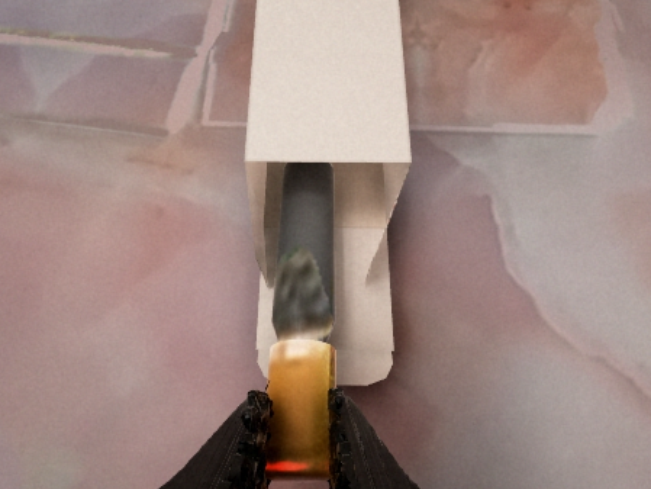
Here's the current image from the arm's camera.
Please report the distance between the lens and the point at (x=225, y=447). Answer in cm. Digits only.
6.7
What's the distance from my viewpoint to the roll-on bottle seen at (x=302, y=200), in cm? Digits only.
12.3
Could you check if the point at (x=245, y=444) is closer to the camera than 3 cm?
No
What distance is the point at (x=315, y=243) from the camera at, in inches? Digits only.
4.6
